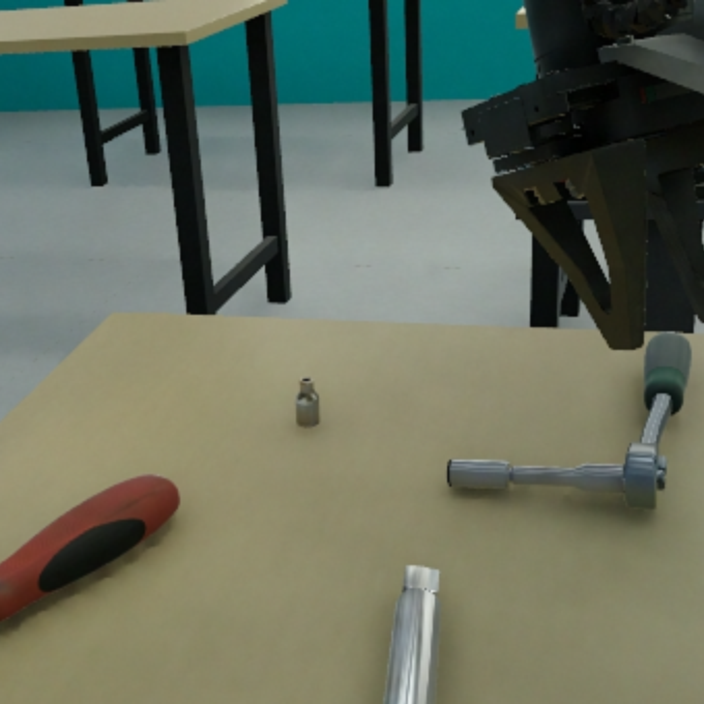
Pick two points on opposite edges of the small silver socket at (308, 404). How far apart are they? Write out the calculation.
Physical size ~ 2.6 cm
Endpoints: (308, 376), (308, 428)
Size in pixels = 428 - 376 = 52 px
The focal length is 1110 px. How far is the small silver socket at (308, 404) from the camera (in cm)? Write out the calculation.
Depth = focal length * physical size / size in pixels = 1110 * 2.6 / 52 = 55.5 cm
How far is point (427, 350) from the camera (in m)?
0.614
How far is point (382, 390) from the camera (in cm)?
57.4
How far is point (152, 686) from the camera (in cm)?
37.8
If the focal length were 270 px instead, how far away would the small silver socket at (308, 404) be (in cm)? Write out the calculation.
Depth = focal length * physical size / size in pixels = 270 * 2.6 / 52 = 13.5 cm
